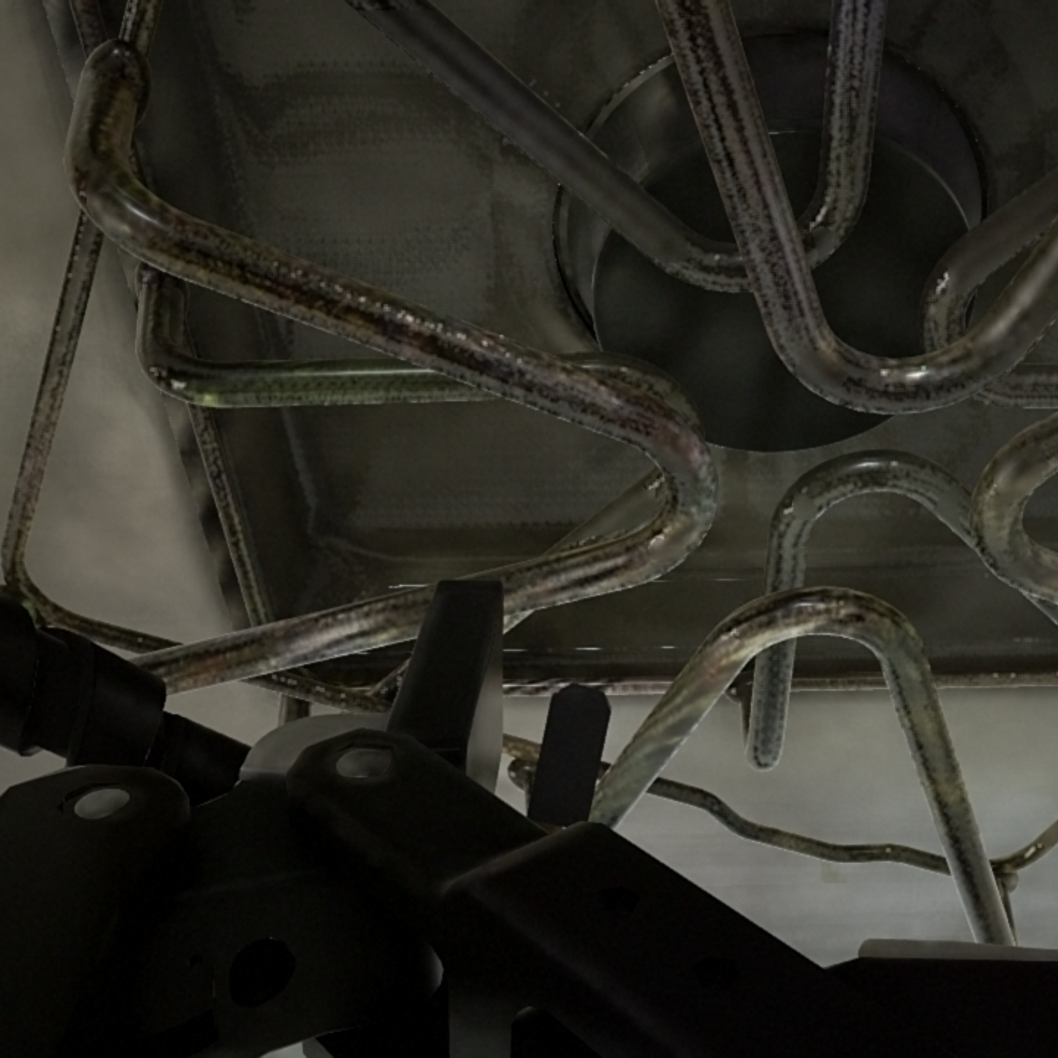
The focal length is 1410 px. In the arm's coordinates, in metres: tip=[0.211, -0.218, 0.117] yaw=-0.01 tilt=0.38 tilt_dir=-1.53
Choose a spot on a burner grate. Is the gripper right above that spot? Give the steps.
Burner grate: at (717, 654)
Going straight down, the gripper lands at: (797, 260)
Offset right in the picture ~ -0.013 m
Offset up in the picture ~ -0.034 m
Picture right, in the arm's axes = (cos(yaw), sin(yaw)) = (cos(-0.01), sin(-0.01)) = (1.000, -0.010)
Picture up, in the arm's axes = (-sin(yaw), cos(yaw)) = (0.010, 1.000)
Move = offset right * picture right + offset up * picture up = -0.013 * (1.000, -0.010) + (-0.034) * (0.010, 1.000) = (-0.013, -0.034) m
Goal = tip + move = (0.211, -0.218) + (-0.013, -0.034) = (0.198, -0.252) m
Distance to move = sqrt((-0.013)**2 + (-0.034)**2) = 0.036 m
Lined up (within 0.02 m)? 0.036 >= 0.02, so no
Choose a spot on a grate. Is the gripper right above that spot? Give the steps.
Grate: at (438, 34)
Going straight down, the gripper lands at: (797, 260)
Offset right in the picture ~ -0.054 m
Offset up in the picture ~ 0.045 m
Picture right, in the arm's axes = (cos(yaw), sin(yaw)) = (cos(-0.01), sin(-0.01)) = (1.000, -0.010)
Picture up, in the arm's axes = (-sin(yaw), cos(yaw)) = (0.010, 1.000)
Move = offset right * picture right + offset up * picture up = -0.054 * (1.000, -0.010) + 0.045 * (0.010, 1.000) = (-0.054, 0.046) m
Goal = tip + move = (0.211, -0.218) + (-0.054, 0.046) = (0.157, -0.172) m
Distance to move = sqrt((-0.054)**2 + 0.046**2) = 0.071 m
Lined up (within 0.02 m)? 0.071 >= 0.02, so no
